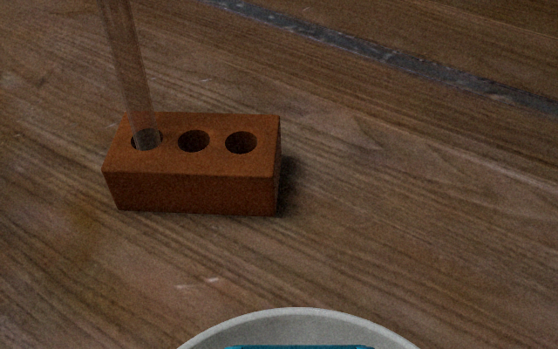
Range to the clear test tube at (141, 113)? 28.9 cm
Range to the orange brown block at (240, 181)? 28.9 cm
Range to the spot at (383, 188)? 32.6 cm
Range to the spot at (191, 83)? 40.4 cm
